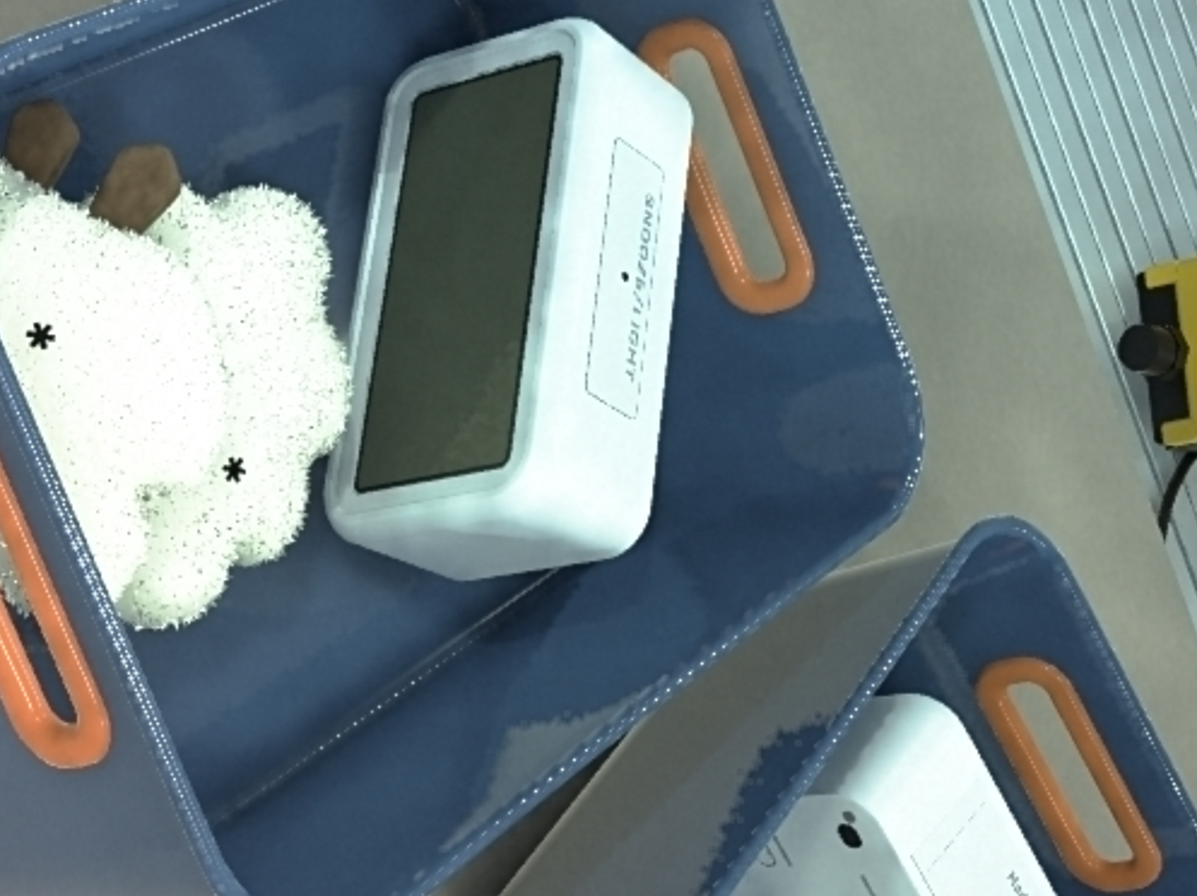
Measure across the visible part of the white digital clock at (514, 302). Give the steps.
Real size ≈ 14.3 cm
Endpoints: (475, 579), (555, 21)
Size in the image = sqrt((555 - 475)^2 + (579 - 21)^2) = 564 px
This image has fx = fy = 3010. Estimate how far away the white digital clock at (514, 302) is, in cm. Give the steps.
Depth = focal length * real size / size in the image = 3010 * 14.3 / 564 = 76.3 cm
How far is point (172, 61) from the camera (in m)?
0.755
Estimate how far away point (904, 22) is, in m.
1.015
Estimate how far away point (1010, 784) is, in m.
0.895
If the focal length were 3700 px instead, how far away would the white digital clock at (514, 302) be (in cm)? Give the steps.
Depth = focal length * real size / size in the image = 3700 * 14.3 / 564 = 93.8 cm
